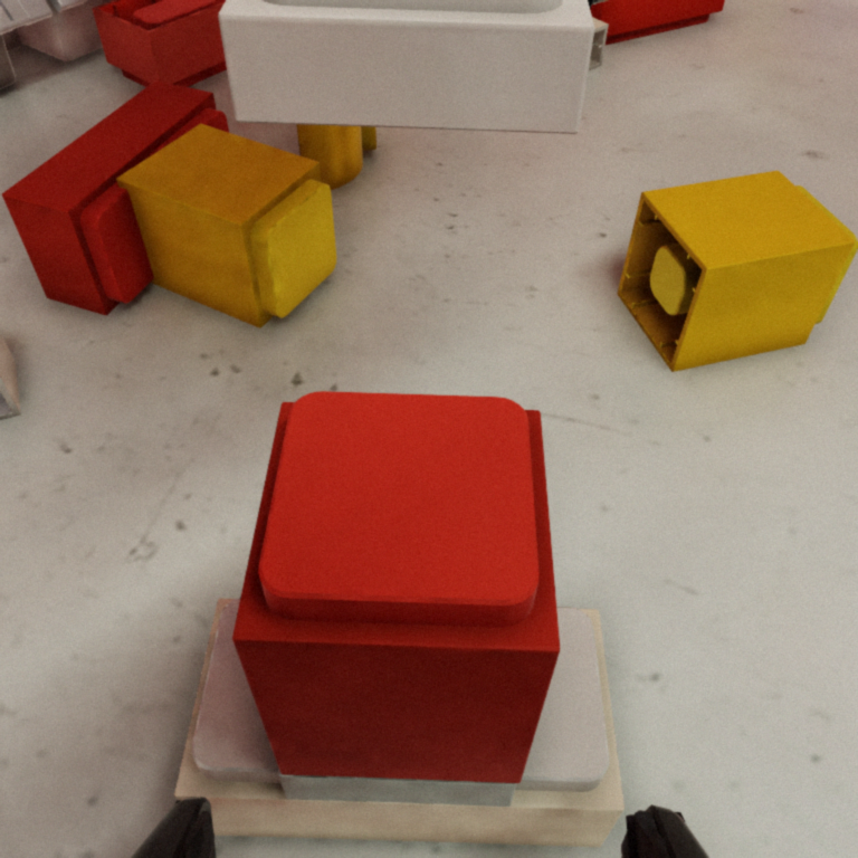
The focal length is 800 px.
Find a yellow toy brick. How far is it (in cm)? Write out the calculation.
Pixel: (219, 227)
Opposite edges: (128, 192), (336, 260)
Size in pixels = sqrt((336 - 128)^2 + (260 - 192)^2) = 219 px
Real size ≈ 5.4 cm
Depth = focal length * real size / size in pixels = 800 * 5.4 / 219 = 19.7 cm
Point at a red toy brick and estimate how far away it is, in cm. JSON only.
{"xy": [53, 205], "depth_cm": 18.8}
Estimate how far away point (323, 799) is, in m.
0.113
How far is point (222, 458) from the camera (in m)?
0.179
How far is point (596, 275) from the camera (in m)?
0.224
